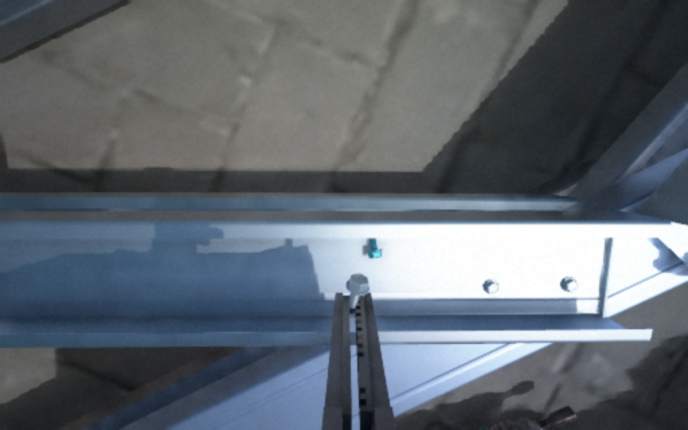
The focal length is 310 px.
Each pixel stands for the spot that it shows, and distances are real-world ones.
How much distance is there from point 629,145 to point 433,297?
20.4 centimetres

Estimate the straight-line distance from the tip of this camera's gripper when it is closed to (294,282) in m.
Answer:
0.068

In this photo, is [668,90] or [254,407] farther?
[668,90]

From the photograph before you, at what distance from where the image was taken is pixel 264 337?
0.177 m

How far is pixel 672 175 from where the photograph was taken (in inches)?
7.54

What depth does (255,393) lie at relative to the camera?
0.225 metres

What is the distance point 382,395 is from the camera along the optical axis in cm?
10.4

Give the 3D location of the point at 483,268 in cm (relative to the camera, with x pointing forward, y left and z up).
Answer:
(20.8, -9.2, -3.5)

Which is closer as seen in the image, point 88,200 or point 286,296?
point 286,296

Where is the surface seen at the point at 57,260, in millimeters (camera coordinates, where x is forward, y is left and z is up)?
(201, 185, -29)

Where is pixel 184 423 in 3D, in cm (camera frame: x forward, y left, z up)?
(22.9, 11.7, -15.3)

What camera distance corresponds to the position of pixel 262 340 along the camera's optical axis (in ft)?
0.582

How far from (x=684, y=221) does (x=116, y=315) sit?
0.344m

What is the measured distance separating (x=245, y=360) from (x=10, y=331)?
0.170 m

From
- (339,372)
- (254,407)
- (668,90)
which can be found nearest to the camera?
(339,372)

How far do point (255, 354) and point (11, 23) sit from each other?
350mm

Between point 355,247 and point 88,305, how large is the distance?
18.1 centimetres

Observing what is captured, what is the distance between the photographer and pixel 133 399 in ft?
1.037

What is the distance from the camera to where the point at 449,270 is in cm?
20.7

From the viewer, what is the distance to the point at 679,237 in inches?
7.90

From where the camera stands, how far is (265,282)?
0.206 meters

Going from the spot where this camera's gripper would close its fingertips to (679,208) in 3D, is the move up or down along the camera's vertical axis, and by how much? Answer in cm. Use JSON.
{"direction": "up", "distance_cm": 4.6}

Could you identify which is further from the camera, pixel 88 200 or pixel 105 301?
pixel 88 200

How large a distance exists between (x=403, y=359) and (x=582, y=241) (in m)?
0.144

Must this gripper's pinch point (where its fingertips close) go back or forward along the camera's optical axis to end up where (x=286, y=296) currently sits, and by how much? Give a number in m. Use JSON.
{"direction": "forward", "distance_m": 0.058}

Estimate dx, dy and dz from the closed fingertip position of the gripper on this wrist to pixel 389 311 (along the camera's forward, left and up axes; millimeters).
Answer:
(62, -26, -23)

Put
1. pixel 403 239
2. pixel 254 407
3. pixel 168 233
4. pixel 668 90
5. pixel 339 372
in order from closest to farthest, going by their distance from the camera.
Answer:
pixel 339 372
pixel 168 233
pixel 403 239
pixel 254 407
pixel 668 90
